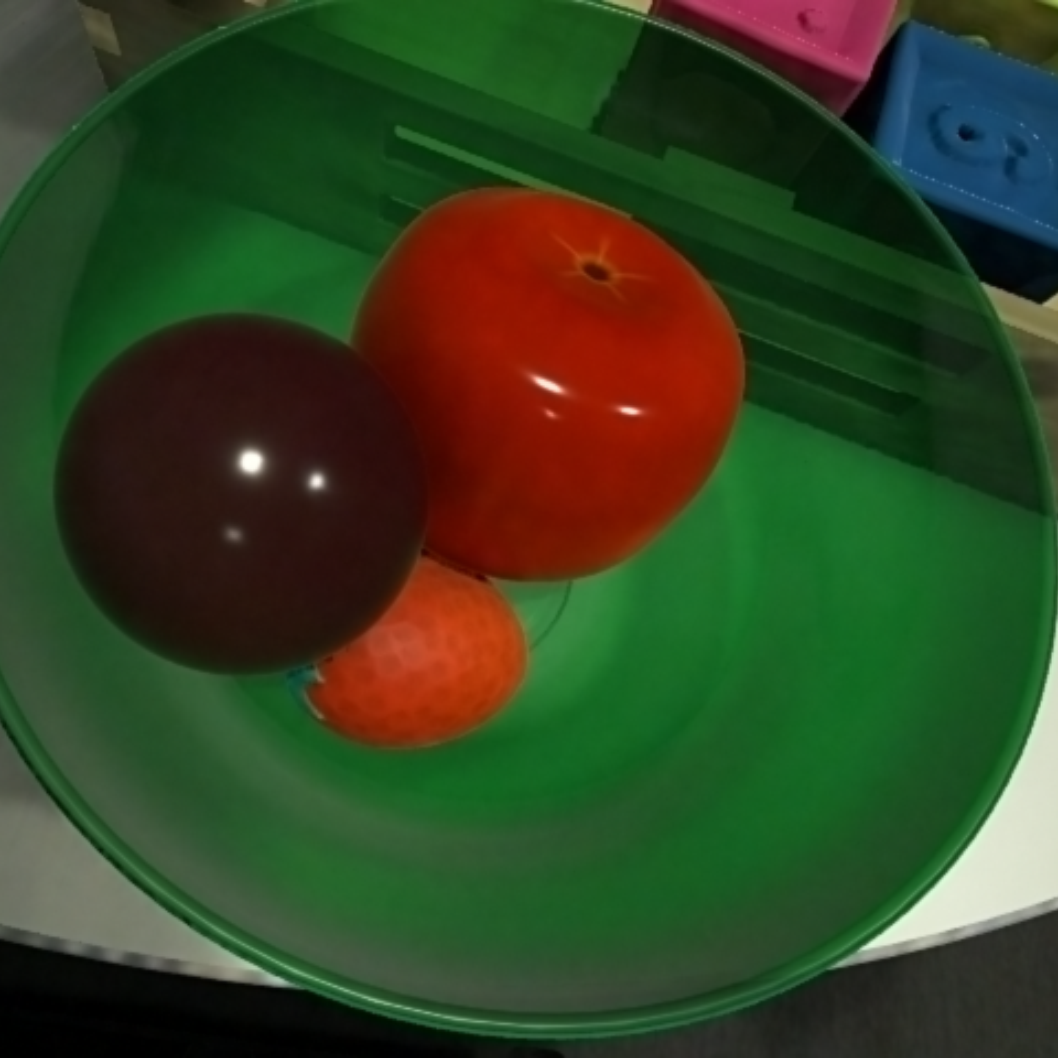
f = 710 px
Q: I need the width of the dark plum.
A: Around 5.0 centimeters, I'd say.
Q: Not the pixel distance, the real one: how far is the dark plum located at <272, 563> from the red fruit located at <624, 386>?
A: Close to 5.8 centimeters.
